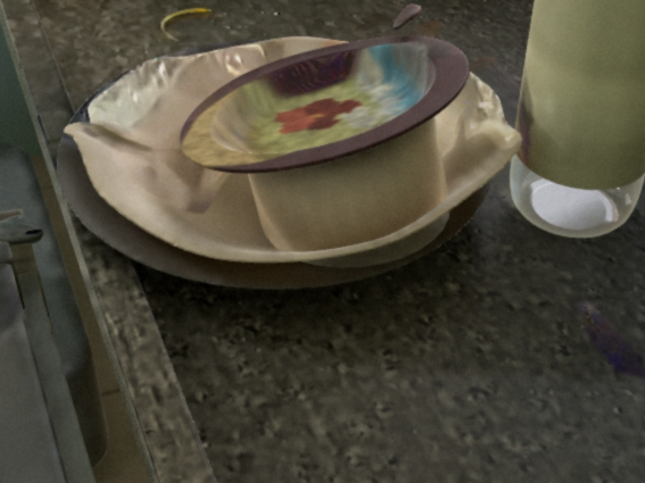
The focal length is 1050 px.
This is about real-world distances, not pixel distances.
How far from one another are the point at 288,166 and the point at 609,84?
0.17m

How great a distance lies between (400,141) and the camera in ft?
1.78

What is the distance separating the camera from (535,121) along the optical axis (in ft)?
1.87

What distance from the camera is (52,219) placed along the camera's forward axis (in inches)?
79.62

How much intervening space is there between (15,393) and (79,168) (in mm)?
132

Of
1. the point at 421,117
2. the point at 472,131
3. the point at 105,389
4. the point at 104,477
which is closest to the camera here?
the point at 421,117

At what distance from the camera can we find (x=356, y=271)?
21.26 inches

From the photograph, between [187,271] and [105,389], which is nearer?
[187,271]

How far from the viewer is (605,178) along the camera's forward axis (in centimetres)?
57.0

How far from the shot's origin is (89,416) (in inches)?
56.24

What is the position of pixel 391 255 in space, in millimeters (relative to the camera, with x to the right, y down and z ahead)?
(36, 7, 546)

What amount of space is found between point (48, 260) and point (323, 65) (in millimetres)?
978

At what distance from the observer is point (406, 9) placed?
632 mm

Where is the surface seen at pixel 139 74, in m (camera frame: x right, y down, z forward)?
(-0.113, -0.104, 0.671)

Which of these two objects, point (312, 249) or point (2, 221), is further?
point (2, 221)

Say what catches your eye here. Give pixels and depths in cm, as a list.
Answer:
- pale green bottle [592,63]: 52.6 cm

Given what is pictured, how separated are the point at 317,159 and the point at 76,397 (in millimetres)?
965

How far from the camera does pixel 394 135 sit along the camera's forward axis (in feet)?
1.68
